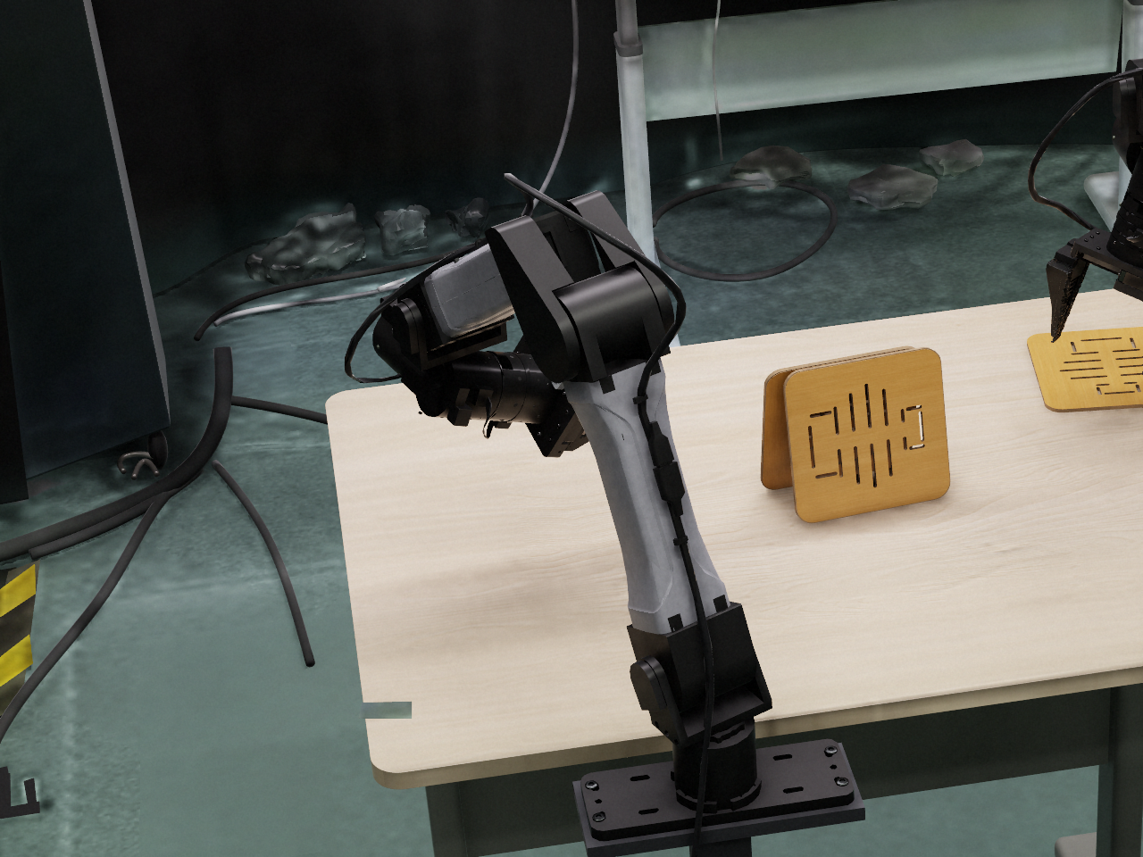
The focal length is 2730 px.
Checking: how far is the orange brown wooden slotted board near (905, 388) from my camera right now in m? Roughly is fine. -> 2.3
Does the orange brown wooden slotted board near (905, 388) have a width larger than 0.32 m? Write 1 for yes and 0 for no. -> 0
